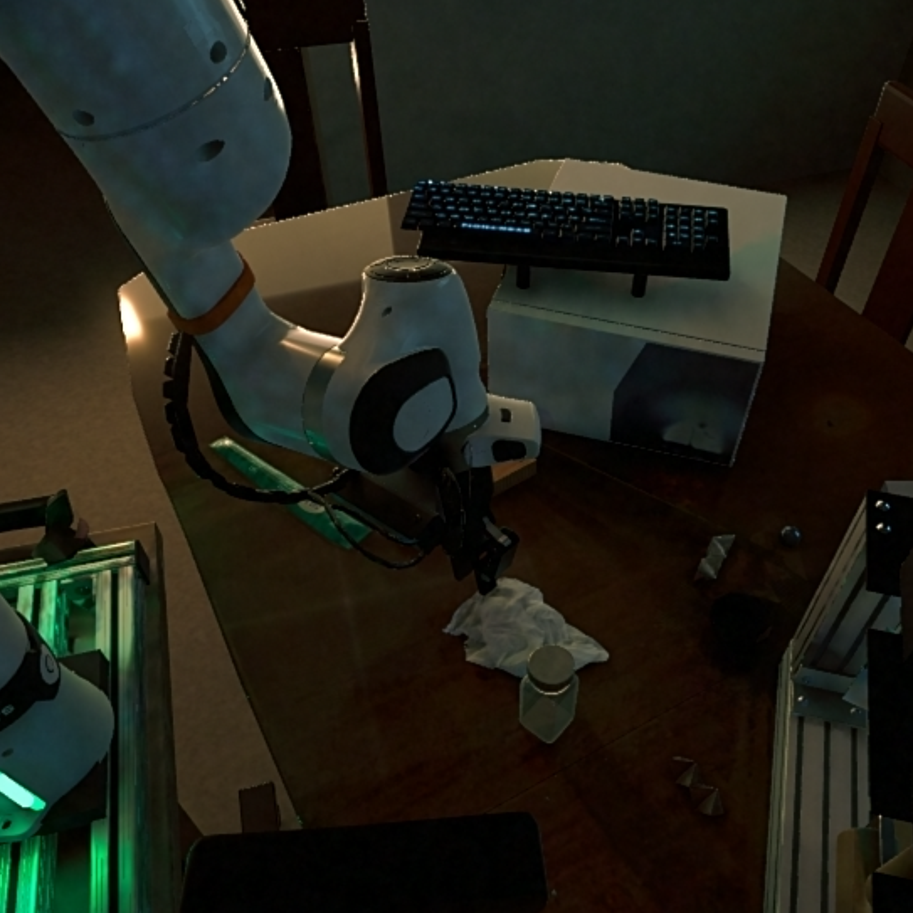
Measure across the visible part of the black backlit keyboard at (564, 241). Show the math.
Physical span ≈ 39.0 cm
Opposite edges: (400, 228), (729, 255)
Span in pixels = sqrt((729 - 400)^2 + (255 - 228)^2) = 330 px
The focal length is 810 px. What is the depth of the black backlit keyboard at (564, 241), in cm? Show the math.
Distance from the camera = focal length * physical span / span in pixels = 810 * 39.0 / 330 = 95.7 cm
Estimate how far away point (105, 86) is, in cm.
37.0
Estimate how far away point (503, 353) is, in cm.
100.7
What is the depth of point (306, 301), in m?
1.232
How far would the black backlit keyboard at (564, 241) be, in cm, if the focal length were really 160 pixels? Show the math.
Distance from the camera = focal length * physical span / span in pixels = 160 * 39.0 / 330 = 18.9 cm
